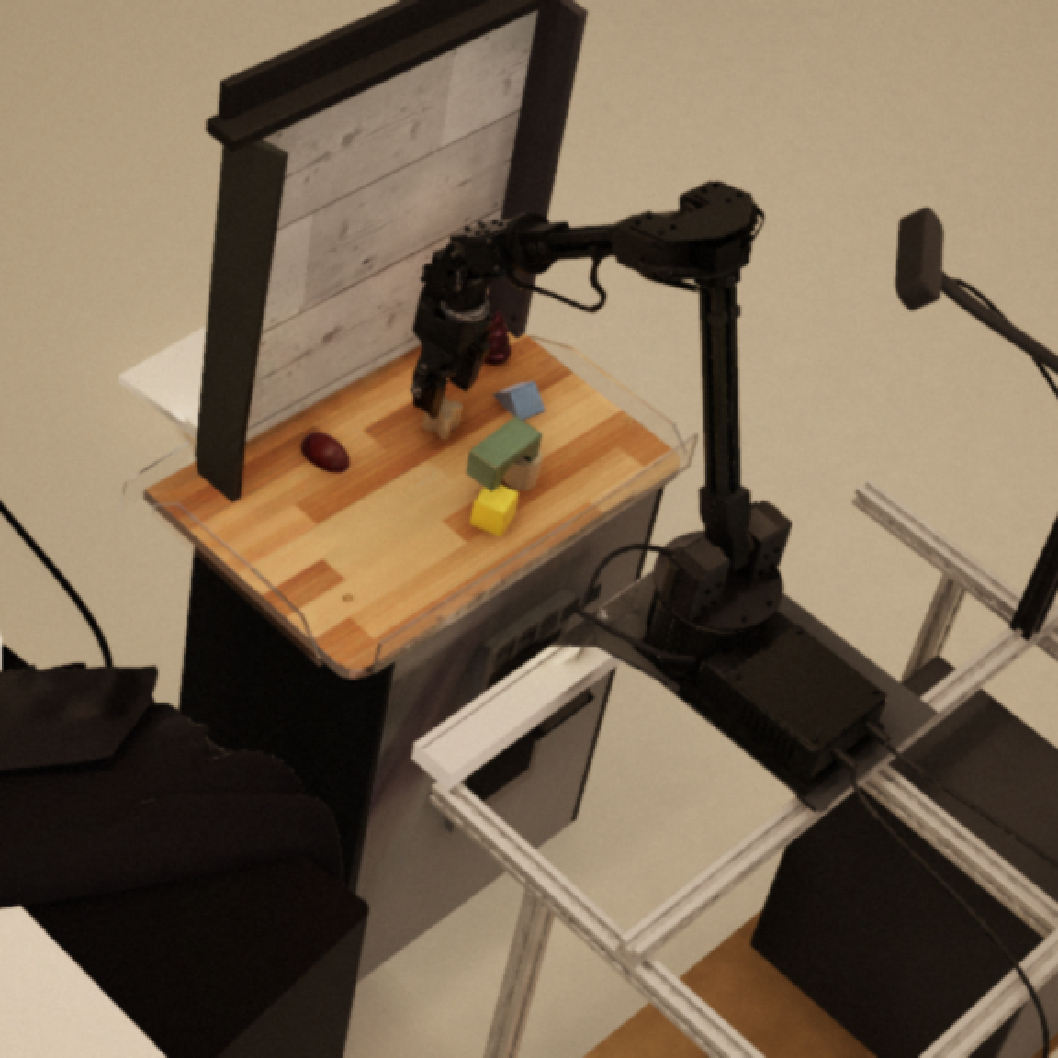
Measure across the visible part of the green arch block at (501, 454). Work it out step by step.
Actual span ~ 6.7 cm
Endpoints: (472, 477), (534, 429)
Apparent span = sqrt((534 - 472)**2 + (477 - 429)**2) = 78 px
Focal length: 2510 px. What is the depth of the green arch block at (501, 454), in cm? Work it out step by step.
Distance from the camera = focal length * actual span / apparent span = 2510 * 6.7 / 78 = 215.6 cm
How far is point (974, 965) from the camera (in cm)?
207.1
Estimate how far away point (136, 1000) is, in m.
1.79
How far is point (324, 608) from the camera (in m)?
2.01
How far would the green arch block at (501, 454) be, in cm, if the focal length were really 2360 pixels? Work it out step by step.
Distance from the camera = focal length * actual span / apparent span = 2360 * 6.7 / 78 = 202.7 cm
